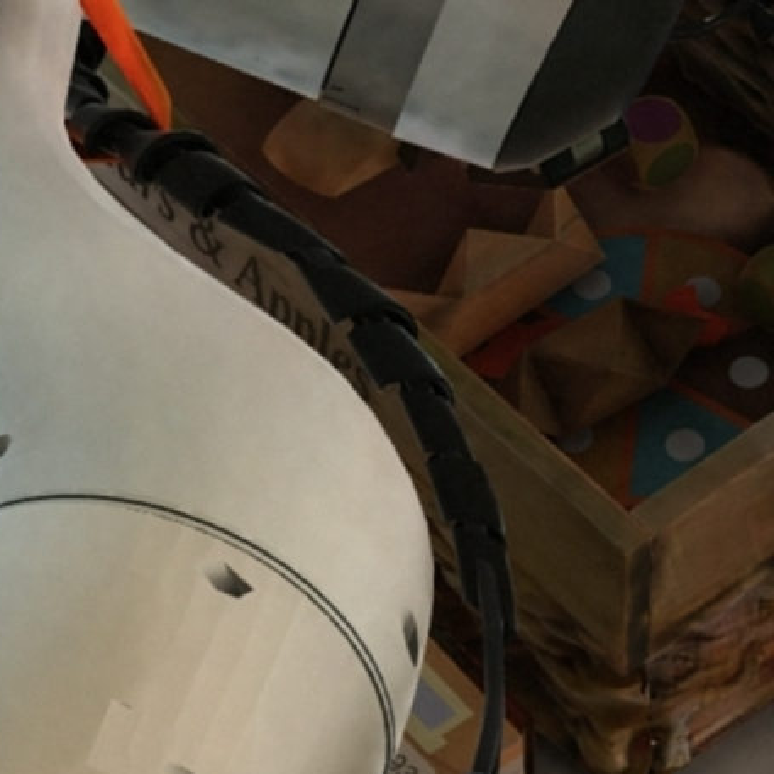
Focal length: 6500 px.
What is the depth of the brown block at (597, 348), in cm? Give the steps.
True size ≈ 2.8 cm
Endpoints: (580, 316), (628, 404)
Size in pixels = √((628 − 580)² + (404 − 316)²) = 100 px
Depth = focal length × true size ÷ size in pixels = 6500 × 2.8 ÷ 100 = 182.0 cm
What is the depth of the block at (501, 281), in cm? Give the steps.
True size ≈ 2.8 cm
Endpoints: (467, 230), (523, 313)
Size in pixels = √((523 − 467)² + (313 − 230)²) = 100 px
Depth = focal length × true size ÷ size in pixels = 6500 × 2.8 ÷ 100 = 182.0 cm
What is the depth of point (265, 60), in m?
1.531
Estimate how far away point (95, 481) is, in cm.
133.8
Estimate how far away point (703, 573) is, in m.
1.682
